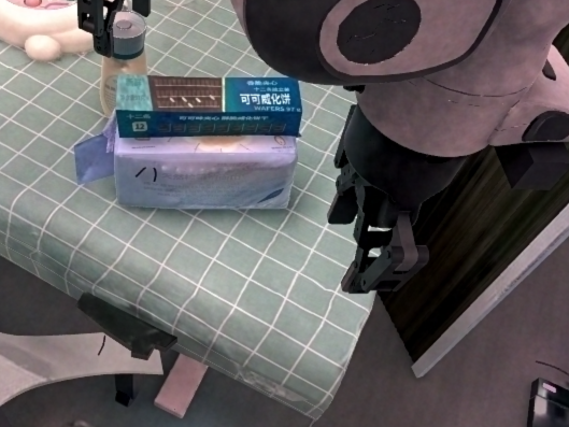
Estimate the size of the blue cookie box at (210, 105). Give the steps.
Physical span ~ 20.2 cm
Endpoints: (116, 105), (302, 105)
Span in the image = 302 - 116 = 186 px
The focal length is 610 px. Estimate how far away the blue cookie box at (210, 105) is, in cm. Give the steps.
Distance = focal length * physical span / span in the image = 610 * 20.2 / 186 = 66.2 cm
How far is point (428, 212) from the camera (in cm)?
129.1
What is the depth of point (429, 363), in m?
1.389
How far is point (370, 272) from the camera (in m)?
0.414
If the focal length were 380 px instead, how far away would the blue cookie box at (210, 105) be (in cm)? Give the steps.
Distance = focal length * physical span / span in the image = 380 * 20.2 / 186 = 41.3 cm
